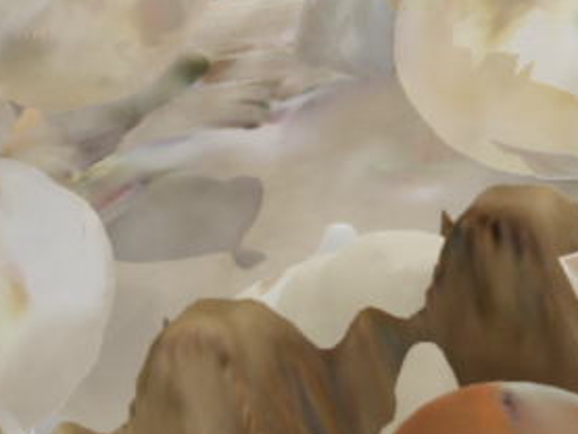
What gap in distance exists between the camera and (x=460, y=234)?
476mm

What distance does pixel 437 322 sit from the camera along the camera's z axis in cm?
48.1

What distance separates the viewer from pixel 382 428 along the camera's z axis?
48.3 cm

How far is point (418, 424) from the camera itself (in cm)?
41.3

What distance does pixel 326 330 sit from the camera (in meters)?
0.493

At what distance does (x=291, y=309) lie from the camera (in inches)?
19.60

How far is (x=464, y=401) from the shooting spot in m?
0.412
